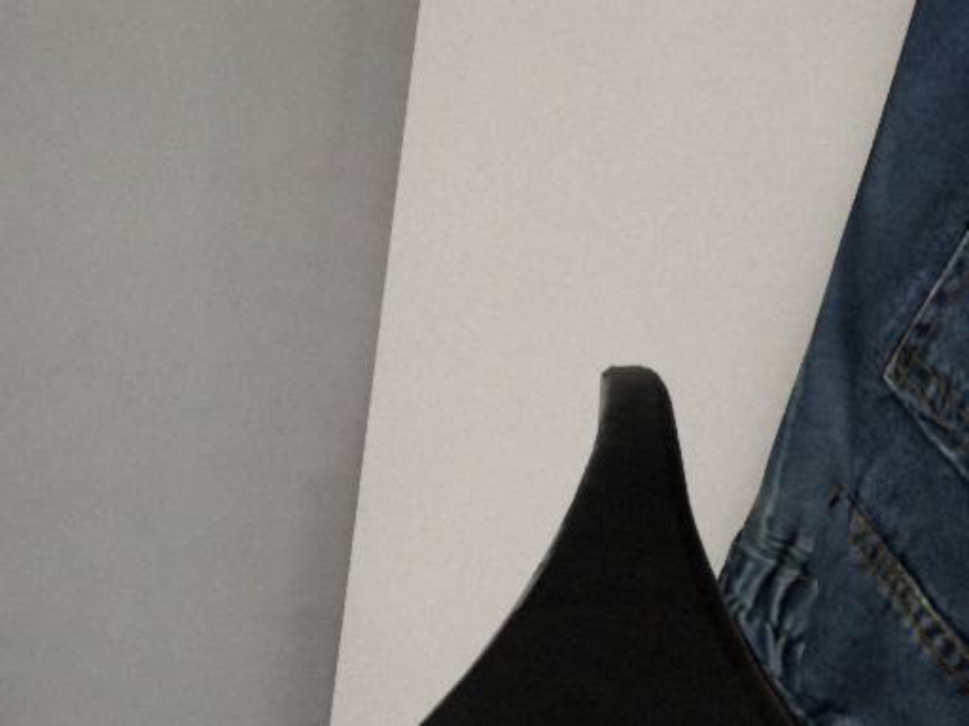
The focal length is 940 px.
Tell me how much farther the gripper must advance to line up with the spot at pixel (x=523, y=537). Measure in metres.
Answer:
0.235
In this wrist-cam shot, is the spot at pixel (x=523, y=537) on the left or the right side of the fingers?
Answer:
left
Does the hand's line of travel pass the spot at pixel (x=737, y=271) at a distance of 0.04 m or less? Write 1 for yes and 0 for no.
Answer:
0
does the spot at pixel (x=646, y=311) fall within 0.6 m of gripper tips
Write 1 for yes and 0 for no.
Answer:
1
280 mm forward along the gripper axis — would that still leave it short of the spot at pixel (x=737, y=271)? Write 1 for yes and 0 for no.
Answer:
0
